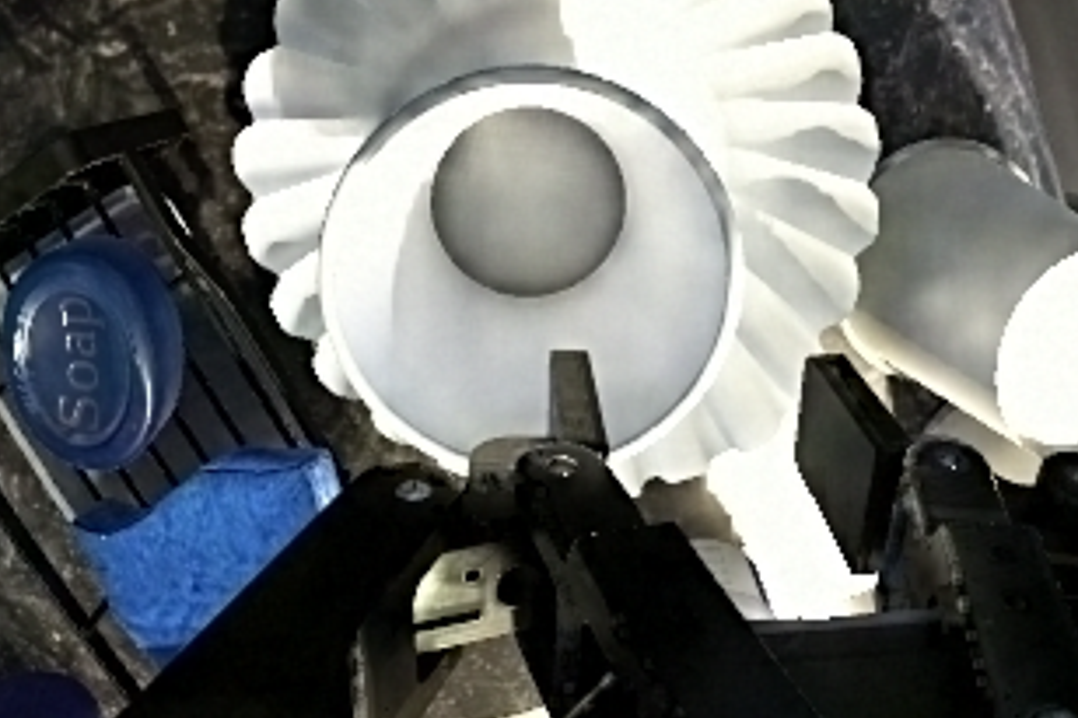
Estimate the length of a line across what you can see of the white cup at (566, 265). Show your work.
Actual size ≈ 8.8 cm
Opposite edges: (318, 271), (741, 261)
Size in pixels = sqrt((741 - 318)^2 + (271 - 261)^2) = 423 px
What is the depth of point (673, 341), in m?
0.227
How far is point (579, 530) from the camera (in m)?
0.107
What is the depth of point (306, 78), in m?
0.285
